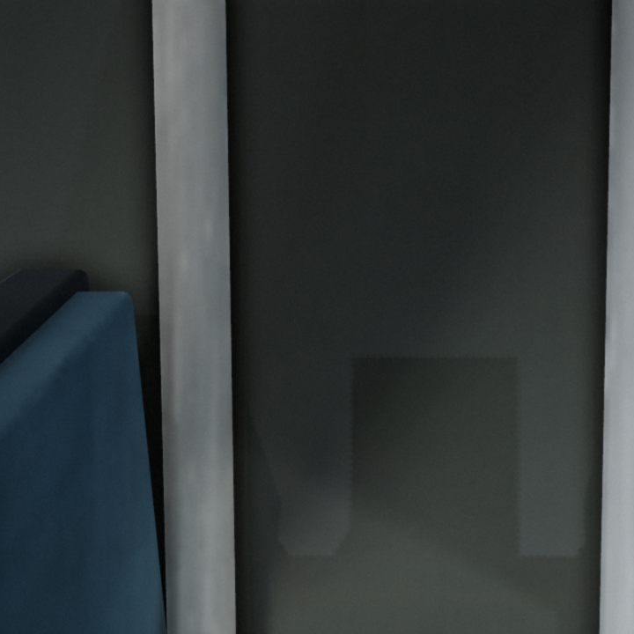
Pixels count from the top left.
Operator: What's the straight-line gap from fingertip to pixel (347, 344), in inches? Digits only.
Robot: 0.5
